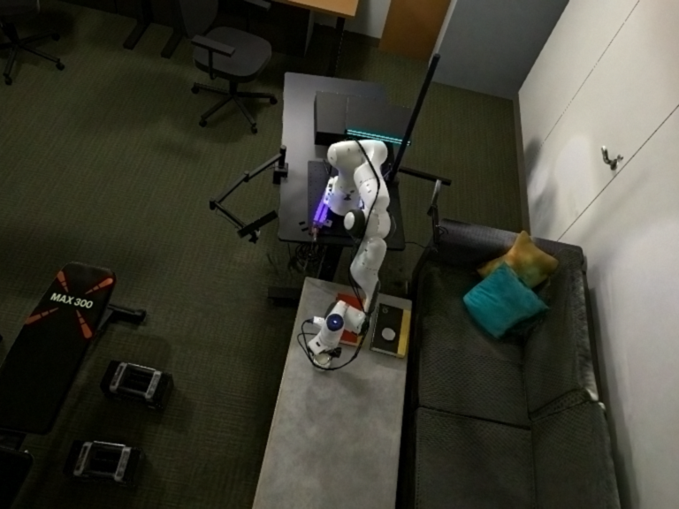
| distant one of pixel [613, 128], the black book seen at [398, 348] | pixel [613, 128] |
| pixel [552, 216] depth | 3.24 metres |
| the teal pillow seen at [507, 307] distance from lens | 2.49 metres |
